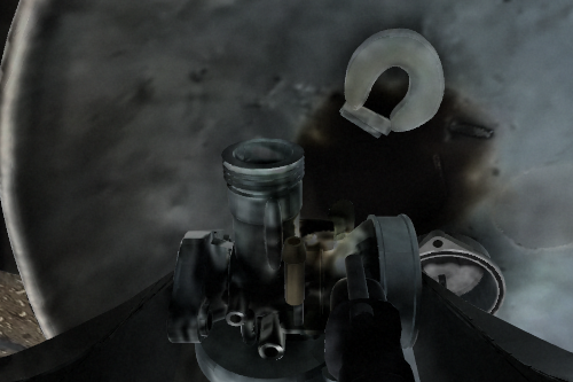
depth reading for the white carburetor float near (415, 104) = 18 centimeters
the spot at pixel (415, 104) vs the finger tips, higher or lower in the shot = higher
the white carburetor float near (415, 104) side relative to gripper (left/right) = right
